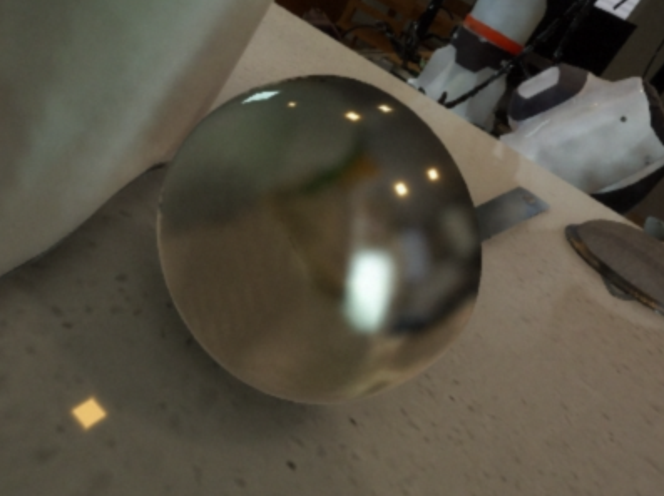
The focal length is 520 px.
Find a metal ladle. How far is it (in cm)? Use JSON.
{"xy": [323, 254], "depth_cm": 7.9}
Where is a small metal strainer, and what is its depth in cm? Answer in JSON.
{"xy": [609, 253], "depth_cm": 26.7}
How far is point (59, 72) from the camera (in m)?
0.080
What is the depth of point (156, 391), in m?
0.106
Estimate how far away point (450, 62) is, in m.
0.942
